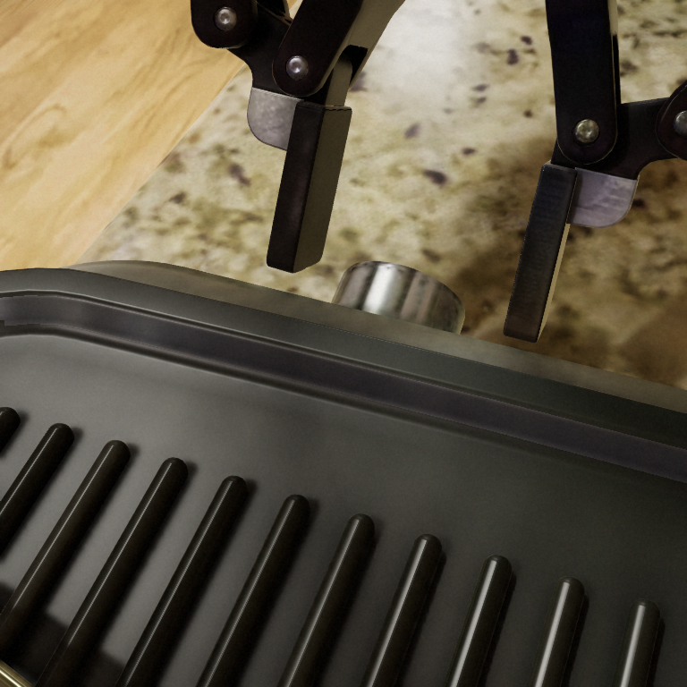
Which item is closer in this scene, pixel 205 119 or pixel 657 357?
pixel 657 357

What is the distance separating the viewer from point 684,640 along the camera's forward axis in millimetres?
149

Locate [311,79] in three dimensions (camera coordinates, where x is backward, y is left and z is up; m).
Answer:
(-0.227, 0.007, 0.056)

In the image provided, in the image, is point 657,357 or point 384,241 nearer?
point 657,357

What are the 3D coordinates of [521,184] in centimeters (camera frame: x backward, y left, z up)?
(-32.8, -5.5, 4.9)

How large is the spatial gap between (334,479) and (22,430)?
5.4cm

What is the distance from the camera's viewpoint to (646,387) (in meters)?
0.197

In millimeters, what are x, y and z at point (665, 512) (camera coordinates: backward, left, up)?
(-162, -49, -26)

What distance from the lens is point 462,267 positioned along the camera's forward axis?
0.308 meters

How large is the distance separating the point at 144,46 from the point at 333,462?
189.8 cm

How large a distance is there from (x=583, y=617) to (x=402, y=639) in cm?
2.6

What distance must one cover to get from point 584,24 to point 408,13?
0.641 ft

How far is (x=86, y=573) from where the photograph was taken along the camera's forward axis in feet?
0.532

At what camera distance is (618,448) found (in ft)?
0.545

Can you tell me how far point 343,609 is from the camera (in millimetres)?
155

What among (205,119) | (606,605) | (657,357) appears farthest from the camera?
(205,119)

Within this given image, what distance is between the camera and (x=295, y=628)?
0.154m

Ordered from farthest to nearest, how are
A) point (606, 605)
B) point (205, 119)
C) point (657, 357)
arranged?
point (205, 119) → point (657, 357) → point (606, 605)

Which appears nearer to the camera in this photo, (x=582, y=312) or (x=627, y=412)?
(x=627, y=412)

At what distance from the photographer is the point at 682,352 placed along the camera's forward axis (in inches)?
11.13

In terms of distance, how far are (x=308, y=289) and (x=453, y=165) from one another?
2.65 inches

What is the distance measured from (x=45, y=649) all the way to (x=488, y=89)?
0.260 meters

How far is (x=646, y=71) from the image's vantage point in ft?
1.179
